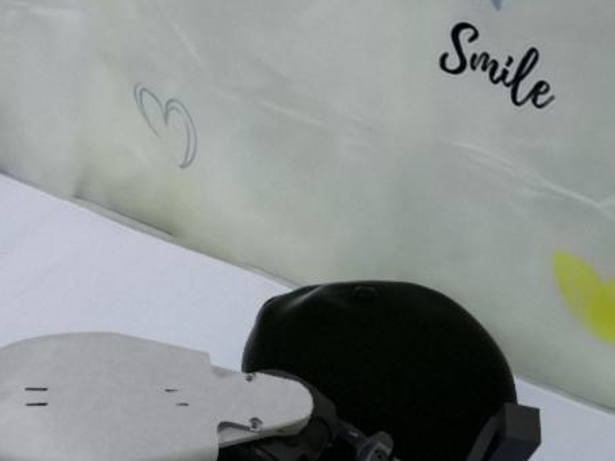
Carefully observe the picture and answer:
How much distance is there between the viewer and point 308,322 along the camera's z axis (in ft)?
2.90

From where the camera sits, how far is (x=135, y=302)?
3.572 feet

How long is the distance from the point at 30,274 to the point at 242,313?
19.0 centimetres

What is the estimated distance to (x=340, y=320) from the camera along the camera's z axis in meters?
0.88

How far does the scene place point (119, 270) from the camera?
3.671 ft

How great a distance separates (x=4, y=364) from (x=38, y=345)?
0.02 metres

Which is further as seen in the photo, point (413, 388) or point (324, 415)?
point (413, 388)

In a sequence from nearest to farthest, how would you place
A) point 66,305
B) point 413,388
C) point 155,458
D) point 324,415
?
point 155,458 → point 324,415 → point 413,388 → point 66,305

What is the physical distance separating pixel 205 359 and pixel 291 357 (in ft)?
0.44

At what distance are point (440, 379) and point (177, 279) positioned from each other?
0.30m

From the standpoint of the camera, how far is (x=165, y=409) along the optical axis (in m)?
0.73

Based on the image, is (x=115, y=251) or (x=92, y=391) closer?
(x=92, y=391)

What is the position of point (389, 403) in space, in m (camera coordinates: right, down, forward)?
(0.052, 0.110, 0.862)

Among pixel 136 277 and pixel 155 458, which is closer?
pixel 155 458

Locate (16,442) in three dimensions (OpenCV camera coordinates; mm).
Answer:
(-150, 110, 697)

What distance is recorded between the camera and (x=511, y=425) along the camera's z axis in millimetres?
807

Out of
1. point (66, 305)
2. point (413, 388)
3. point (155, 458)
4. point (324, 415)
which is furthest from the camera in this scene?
point (66, 305)

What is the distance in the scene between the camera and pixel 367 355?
86.7 centimetres

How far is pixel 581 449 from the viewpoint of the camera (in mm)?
943

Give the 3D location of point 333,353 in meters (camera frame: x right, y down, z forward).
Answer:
(0.017, 0.079, 0.868)

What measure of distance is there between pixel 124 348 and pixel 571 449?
0.36 m

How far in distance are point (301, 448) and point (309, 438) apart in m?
0.02

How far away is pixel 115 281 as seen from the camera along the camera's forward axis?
43.68 inches
